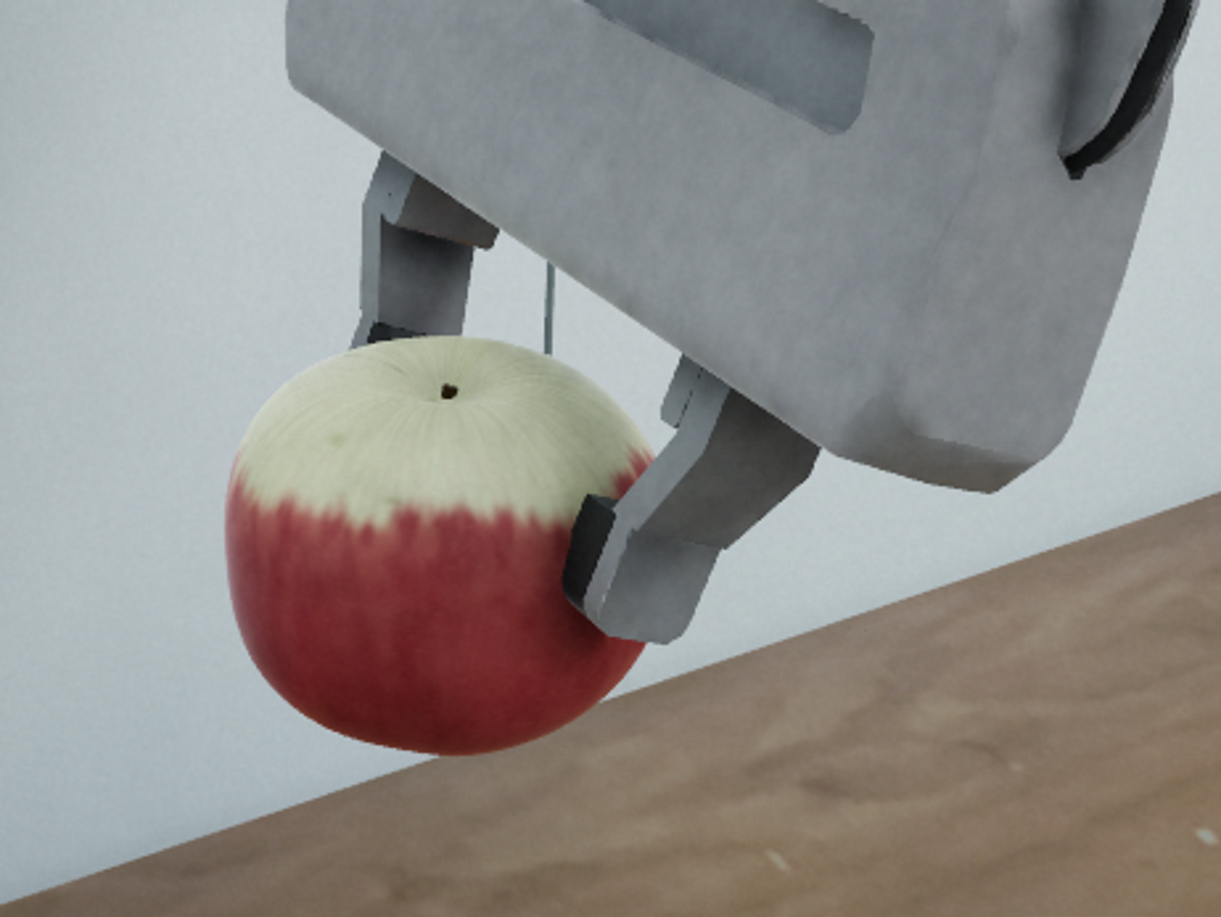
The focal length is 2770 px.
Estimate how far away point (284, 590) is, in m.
0.439
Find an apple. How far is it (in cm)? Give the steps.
Pixel: (395, 622)
Opposite edges: (428, 754), (446, 335)
Size in pixels = sqrt((446 - 428)^2 + (754 - 335)^2) = 419 px
Actual size: about 7.1 cm
Depth = focal length * actual size / size in pixels = 2770 * 7.1 / 419 = 46.9 cm
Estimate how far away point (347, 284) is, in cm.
73.6
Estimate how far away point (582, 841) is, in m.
0.692
